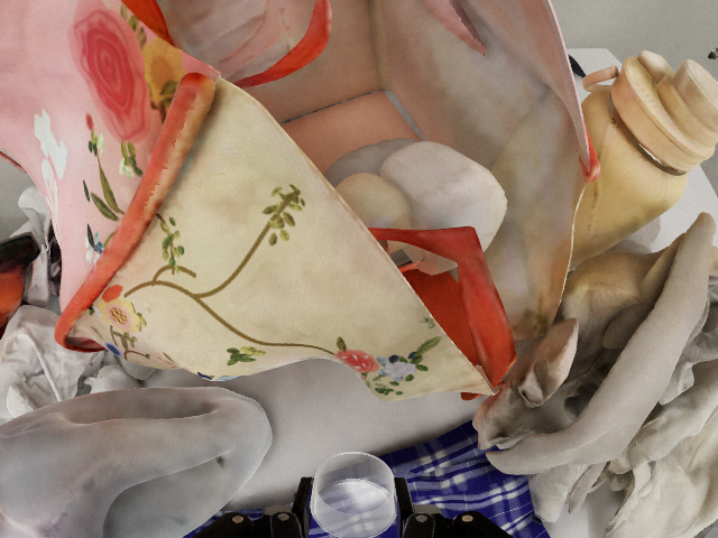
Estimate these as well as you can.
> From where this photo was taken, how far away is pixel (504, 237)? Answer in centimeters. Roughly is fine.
Roughly 20 cm
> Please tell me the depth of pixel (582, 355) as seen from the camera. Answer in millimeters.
Roughly 162 mm
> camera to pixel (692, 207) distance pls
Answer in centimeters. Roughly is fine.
Roughly 30 cm
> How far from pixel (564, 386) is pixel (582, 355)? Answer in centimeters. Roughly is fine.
Roughly 3 cm
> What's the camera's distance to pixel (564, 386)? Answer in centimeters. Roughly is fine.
Roughly 17 cm
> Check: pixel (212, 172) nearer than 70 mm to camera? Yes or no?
No
